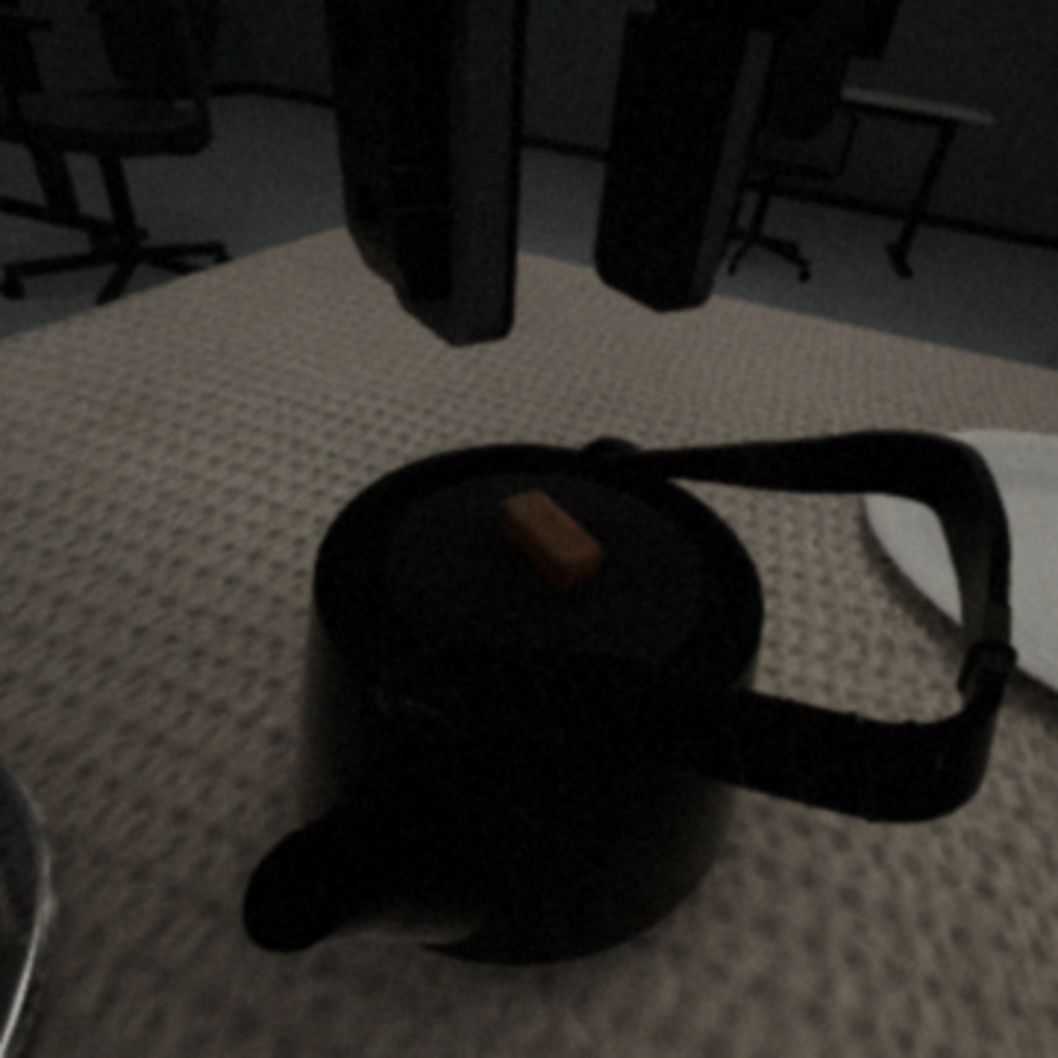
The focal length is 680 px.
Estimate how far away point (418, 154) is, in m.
0.072
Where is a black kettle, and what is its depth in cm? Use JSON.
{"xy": [445, 815], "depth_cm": 9.9}
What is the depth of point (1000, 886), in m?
0.142
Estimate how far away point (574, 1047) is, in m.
0.110
